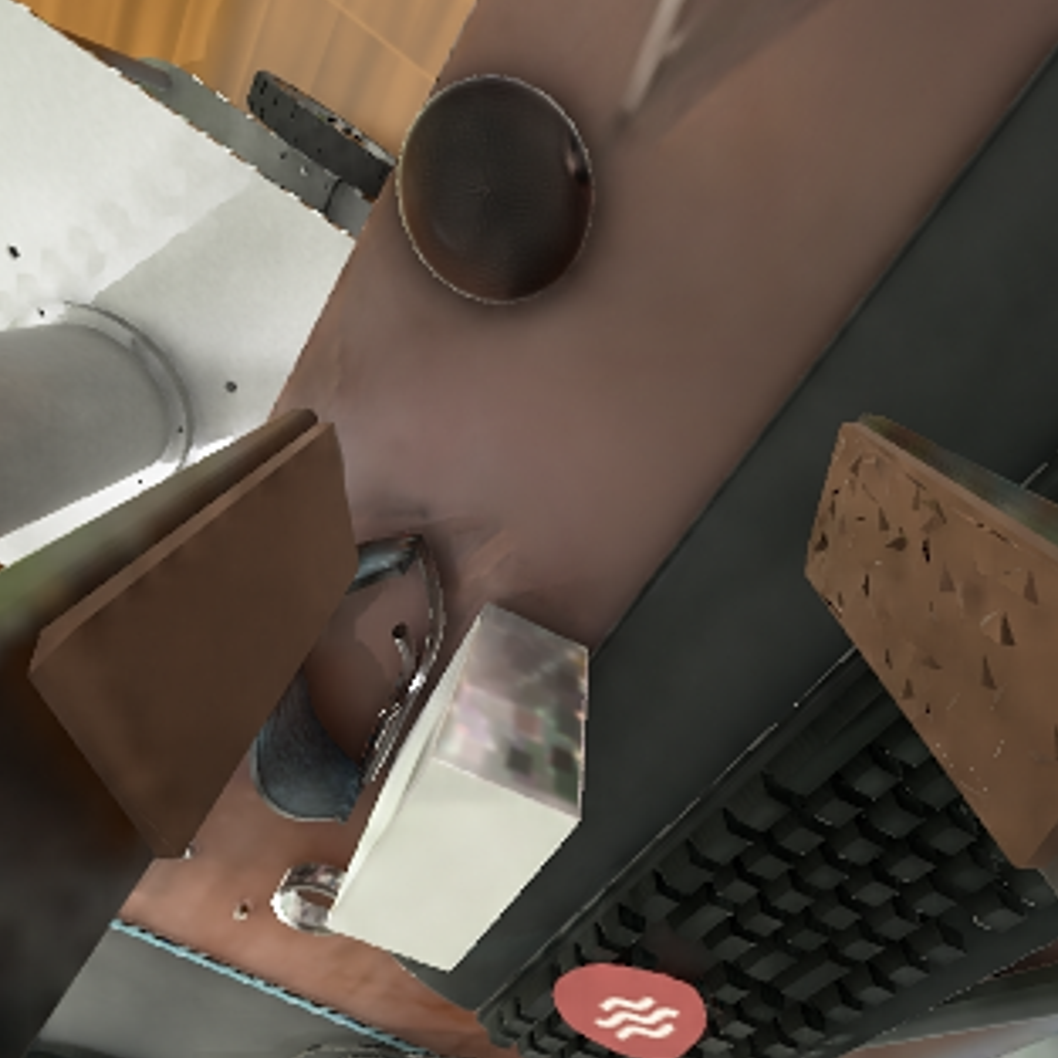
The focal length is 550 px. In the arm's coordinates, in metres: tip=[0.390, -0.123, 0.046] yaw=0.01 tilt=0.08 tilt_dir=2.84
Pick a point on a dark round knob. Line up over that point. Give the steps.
Dark round knob: at (518, 180)
Going straight down, the gripper lands at: (597, 370)
Error right in the image ≈ -0.021 m
Error up in the image ≈ 0.050 m
Image right, in the arm's axes = (cos(yaw), sin(yaw)) = (cos(0.01), sin(0.01)) = (1.000, 0.010)
Image up, in the arm's axes = (-sin(yaw), cos(yaw)) = (-0.010, 1.000)
Move = error right * image right + error up * image up = -0.021 * (1.000, 0.010) + 0.050 * (-0.010, 1.000) = (-0.022, 0.050) m
New position = tip + move = (0.390, -0.123) + (-0.022, 0.050) = (0.368, -0.073) m
Length of the move = sqrt((-0.022)^2 + 0.050^2) = 0.055 m
Lined up to begin with (within 0.02 m)? 0.055 >= 0.02, so no
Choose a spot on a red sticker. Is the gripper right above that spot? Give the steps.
Red sticker: at (630, 1008)
Going straight down, the gripper lands at: (597, 370)
Error right in the image ≈ 0.028 m
Error up in the image ≈ -0.296 m
Image right, in the arm's axes = (cos(yaw), sin(yaw)) = (cos(0.01), sin(0.01)) = (1.000, 0.010)
Image up, in the arm's axes = (-sin(yaw), cos(yaw)) = (-0.010, 1.000)
Move = error right * image right + error up * image up = 0.028 * (1.000, 0.010) + (-0.296) * (-0.010, 1.000) = (0.031, -0.296) m
New position = tip + move = (0.390, -0.123) + (0.031, -0.296) = (0.421, -0.419) m
Length of the move = sqrt(0.031^2 + (-0.296)^2) = 0.298 m
Lined up (within 0.02 m)? 0.298 >= 0.02, so no
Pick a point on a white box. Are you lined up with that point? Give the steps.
White box: at (447, 843)
Going straight down, the gripper lands at: (597, 370)
Error right in the image ≈ -0.037 m
Error up in the image ≈ -0.124 m
Image right, in the arm's axes = (cos(yaw), sin(yaw)) = (cos(0.01), sin(0.01)) = (1.000, 0.010)
Image up, in the arm's axes = (-sin(yaw), cos(yaw)) = (-0.010, 1.000)
Move = error right * image right + error up * image up = -0.037 * (1.000, 0.010) + (-0.124) * (-0.010, 1.000) = (-0.036, -0.124) m
New position = tip + move = (0.390, -0.123) + (-0.036, -0.124) = (0.354, -0.247) m
Length of the move = sqrt((-0.036)^2 + (-0.124)^2) = 0.129 m
Lined up (within 0.02 m)? 0.129 >= 0.02, so no
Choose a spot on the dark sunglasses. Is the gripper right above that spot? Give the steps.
Dark sunglasses: at (302, 748)
Going straight down, the gripper lands at: (597, 370)
Error right in the image ≈ -0.121 m
Error up in the image ≈ -0.160 m
Image right, in the arm's axes = (cos(yaw), sin(yaw)) = (cos(0.01), sin(0.01)) = (1.000, 0.010)
Image up, in the arm's axes = (-sin(yaw), cos(yaw)) = (-0.010, 1.000)
Move = error right * image right + error up * image up = -0.121 * (1.000, 0.010) + (-0.160) * (-0.010, 1.000) = (-0.119, -0.161) m
New position = tip + move = (0.390, -0.123) + (-0.119, -0.161) = (0.271, -0.284) m
Length of the move = sqrt((-0.119)^2 + (-0.161)^2) = 0.200 m
Lined up (within 0.02 m)? 0.200 >= 0.02, so no
